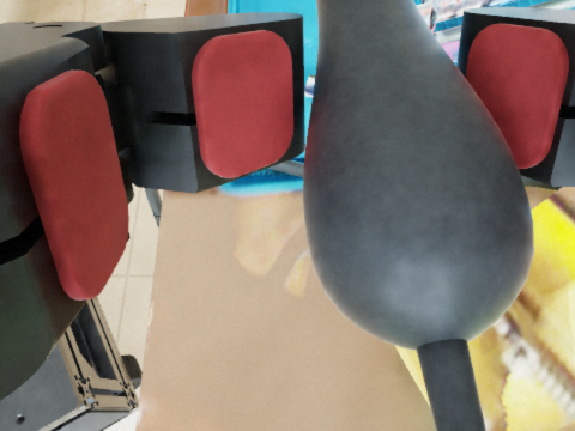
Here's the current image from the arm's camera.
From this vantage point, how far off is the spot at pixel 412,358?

Around 7.2 in.

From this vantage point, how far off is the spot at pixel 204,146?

Around 4.5 in.

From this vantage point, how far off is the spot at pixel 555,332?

Around 7.2 in.

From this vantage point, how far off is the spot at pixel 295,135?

Around 5.5 in.

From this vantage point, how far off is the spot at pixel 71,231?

Around 2.8 in.

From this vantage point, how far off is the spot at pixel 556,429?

Around 6.7 in.

